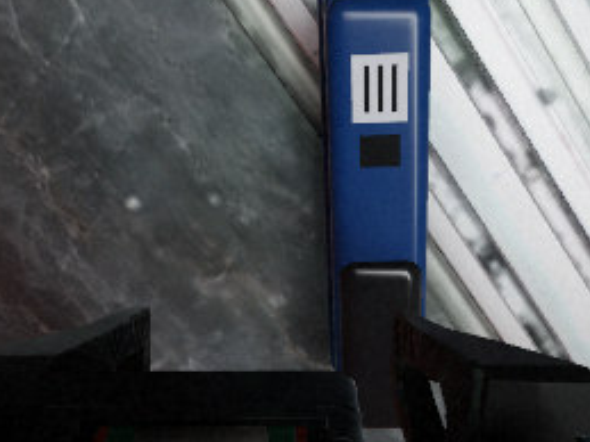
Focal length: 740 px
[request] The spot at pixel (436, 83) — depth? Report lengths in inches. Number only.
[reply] 10.1
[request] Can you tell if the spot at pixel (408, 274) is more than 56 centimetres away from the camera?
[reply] no
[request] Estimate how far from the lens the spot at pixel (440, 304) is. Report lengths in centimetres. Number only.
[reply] 29.8
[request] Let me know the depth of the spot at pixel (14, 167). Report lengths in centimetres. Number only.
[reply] 27.4
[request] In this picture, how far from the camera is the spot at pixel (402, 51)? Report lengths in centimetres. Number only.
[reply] 20.9
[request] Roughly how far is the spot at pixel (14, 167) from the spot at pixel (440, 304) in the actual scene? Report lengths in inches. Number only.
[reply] 6.8
